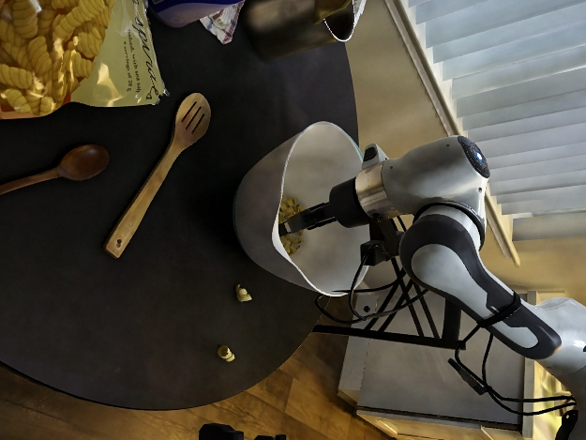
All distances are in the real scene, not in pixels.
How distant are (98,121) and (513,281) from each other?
80.74 inches

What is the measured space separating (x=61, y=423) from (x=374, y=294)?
1712mm

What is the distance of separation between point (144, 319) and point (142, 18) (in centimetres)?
39.7

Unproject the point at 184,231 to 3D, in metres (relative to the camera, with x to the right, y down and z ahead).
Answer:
(-0.163, 0.017, 0.788)

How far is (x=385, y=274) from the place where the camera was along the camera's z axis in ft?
8.289

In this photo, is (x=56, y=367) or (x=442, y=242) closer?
(x=56, y=367)

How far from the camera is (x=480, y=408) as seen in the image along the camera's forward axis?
2.161 m

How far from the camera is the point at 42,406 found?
135.6 cm

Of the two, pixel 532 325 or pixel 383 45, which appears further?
pixel 383 45

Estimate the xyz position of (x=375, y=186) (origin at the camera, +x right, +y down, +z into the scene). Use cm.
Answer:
(12.1, -4.9, 76.3)

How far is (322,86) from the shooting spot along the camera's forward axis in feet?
3.846

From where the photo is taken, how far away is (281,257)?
2.487 feet

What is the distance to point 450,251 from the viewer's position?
0.659 meters

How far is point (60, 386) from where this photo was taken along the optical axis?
60.6 cm

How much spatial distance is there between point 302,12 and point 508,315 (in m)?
0.584

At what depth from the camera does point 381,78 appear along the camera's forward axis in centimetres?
152.6

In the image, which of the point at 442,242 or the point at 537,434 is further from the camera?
the point at 537,434
